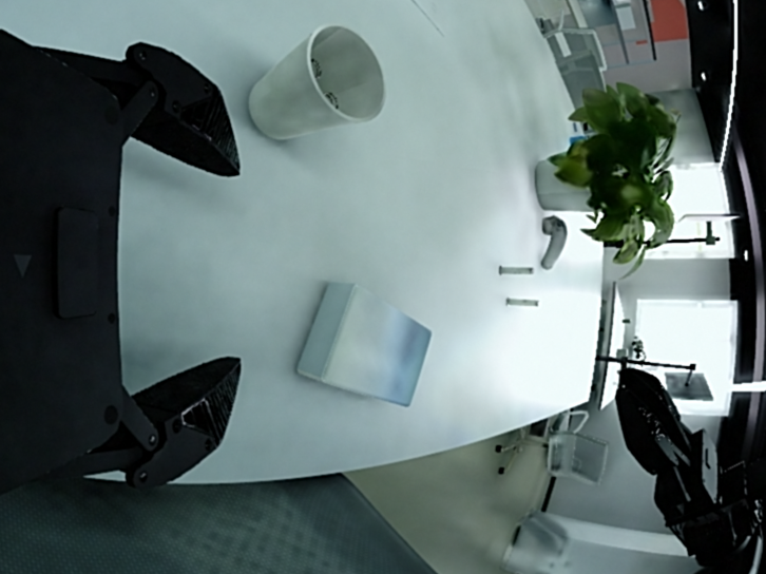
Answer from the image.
### is it lined up with the spot at (262, 278) within 2.7 cm or not
Return JSON.
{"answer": true}

### is it lined up with the spot at (391, 198) within 4 cm or not
Return JSON.
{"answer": false}

### How far must you still advance to be level with the spot at (262, 278), in cm? Return JSON.
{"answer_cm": 5.7}

### What is the forward (approach-axis) distance from the jaw tips to the spot at (391, 198), in cm? Return JSON.
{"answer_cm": 17.5}

### Calculate the gripper-frame translation, excluding approach, that aligns the gripper with the spot at (199, 464). Measure in cm. Return JSON. Positive means right and down.
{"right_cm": -5.1, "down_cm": 14.1}

